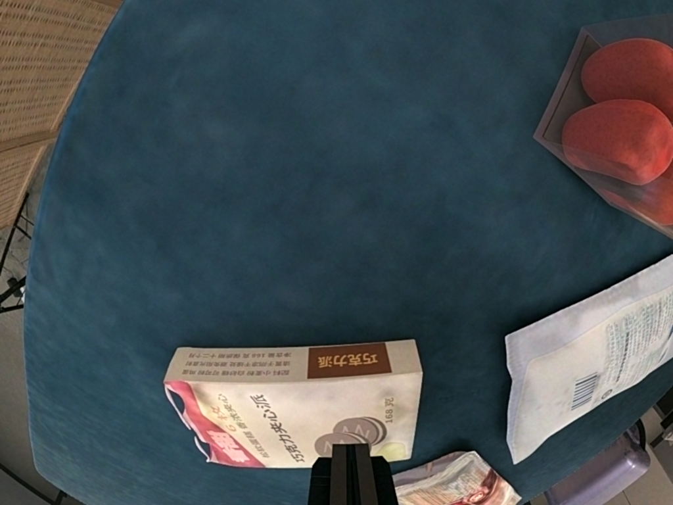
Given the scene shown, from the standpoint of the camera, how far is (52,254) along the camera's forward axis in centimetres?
17.7

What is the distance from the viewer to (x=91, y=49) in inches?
26.20

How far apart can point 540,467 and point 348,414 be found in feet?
1.103

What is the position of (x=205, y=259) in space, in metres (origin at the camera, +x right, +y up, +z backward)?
(-0.075, -0.004, -0.181)

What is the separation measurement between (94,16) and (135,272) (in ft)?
3.033

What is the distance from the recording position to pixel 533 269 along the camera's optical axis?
188mm

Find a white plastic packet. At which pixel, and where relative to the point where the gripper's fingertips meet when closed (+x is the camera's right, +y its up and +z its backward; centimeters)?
(553, 391), offset (16.2, -2.6, -9.9)

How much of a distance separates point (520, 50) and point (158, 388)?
337mm

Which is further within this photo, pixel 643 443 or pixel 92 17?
pixel 92 17

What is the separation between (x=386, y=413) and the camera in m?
0.194

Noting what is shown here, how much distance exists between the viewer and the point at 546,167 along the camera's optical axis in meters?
0.161

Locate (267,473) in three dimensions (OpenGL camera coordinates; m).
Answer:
(-0.070, -0.225, -0.283)

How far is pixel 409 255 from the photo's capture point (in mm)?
182

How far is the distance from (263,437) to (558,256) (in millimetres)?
233

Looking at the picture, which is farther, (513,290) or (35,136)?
(35,136)

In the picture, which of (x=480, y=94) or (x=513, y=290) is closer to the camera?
(x=480, y=94)

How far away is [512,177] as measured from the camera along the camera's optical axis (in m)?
0.164

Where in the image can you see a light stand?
(8,293)

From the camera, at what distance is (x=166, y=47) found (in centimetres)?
13.2
